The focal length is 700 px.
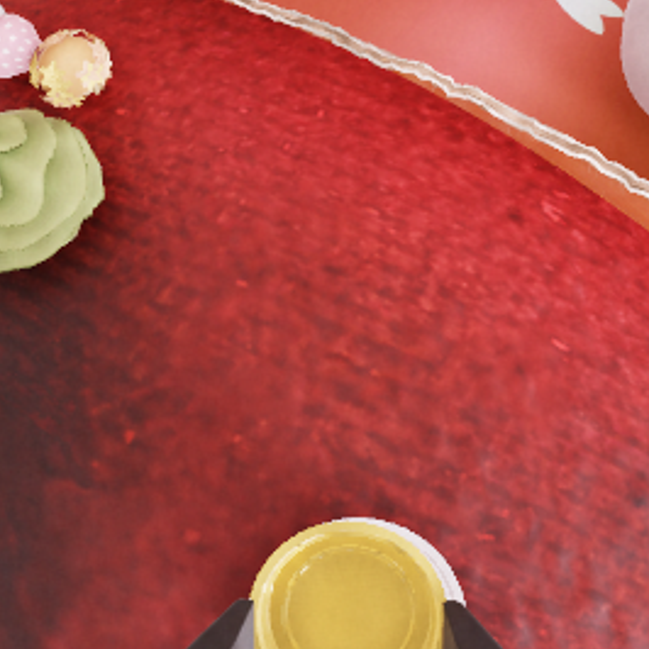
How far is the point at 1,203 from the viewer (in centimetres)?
13.8

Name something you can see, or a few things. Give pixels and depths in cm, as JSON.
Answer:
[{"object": "green swirled ornament", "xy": [6, 159], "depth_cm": 13.5}, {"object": "yellow bottle cap", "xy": [320, 633], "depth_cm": 11.0}]

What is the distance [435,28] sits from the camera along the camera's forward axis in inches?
6.72

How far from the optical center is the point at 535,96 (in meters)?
0.163

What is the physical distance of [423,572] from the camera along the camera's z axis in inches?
4.11

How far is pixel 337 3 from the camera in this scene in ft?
0.573

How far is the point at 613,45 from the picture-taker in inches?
6.61
